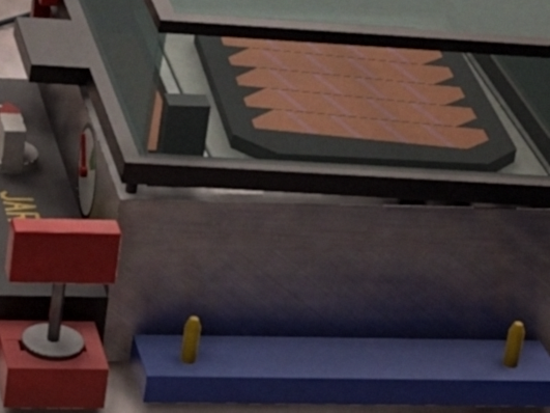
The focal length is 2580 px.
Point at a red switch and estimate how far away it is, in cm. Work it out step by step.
Location: (39, 241)
Edge pixels: (61, 360), (64, 219)
Span in the image = sqrt((64 - 61)^2 + (360 - 219)^2) = 141 px
Physical span: about 5.9 cm
Distance from the camera = focal length * physical span / span in the image = 2580 * 5.9 / 141 = 108.0 cm
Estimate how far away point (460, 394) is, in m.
1.08
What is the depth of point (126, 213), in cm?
106.2
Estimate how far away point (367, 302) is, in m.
1.10
